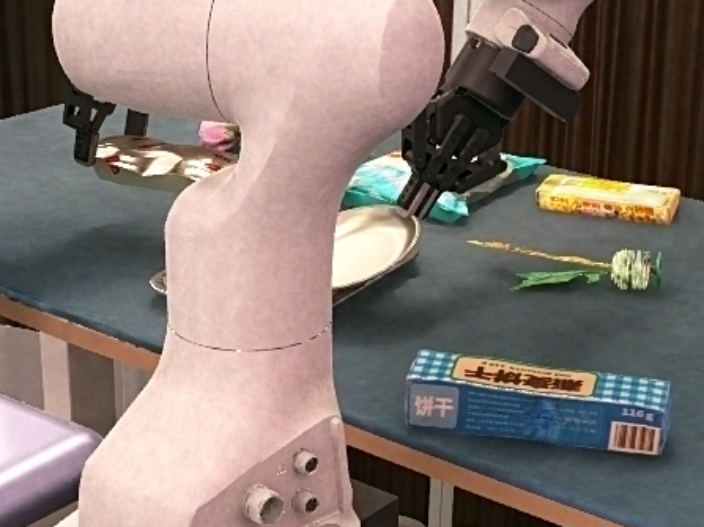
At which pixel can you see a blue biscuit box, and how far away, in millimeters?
[555,403], 1256 millimeters

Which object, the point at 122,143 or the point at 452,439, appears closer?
the point at 452,439

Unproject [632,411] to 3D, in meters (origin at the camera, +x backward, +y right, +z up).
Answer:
(-1.243, 0.216, -0.114)

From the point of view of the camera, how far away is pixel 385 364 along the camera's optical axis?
141.1cm

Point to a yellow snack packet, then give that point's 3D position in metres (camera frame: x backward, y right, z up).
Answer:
(570,191), at (-1.797, 0.243, 0.080)

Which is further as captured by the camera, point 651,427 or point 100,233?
point 100,233

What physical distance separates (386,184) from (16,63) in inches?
36.30

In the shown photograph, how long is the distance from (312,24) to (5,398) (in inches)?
18.48

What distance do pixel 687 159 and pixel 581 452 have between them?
2.453 ft

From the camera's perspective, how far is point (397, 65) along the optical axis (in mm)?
961

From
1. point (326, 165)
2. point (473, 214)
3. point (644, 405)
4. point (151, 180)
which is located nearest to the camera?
point (326, 165)

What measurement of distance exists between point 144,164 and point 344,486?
61.6cm

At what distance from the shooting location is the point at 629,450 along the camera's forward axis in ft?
4.125

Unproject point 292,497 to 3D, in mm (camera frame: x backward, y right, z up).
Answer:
(-1081, -40, -156)

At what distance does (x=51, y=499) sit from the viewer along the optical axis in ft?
3.861

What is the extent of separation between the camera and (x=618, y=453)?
126.0 centimetres

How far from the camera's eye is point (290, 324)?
1054 millimetres

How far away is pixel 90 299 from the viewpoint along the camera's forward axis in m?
1.540

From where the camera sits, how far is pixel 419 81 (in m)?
0.976
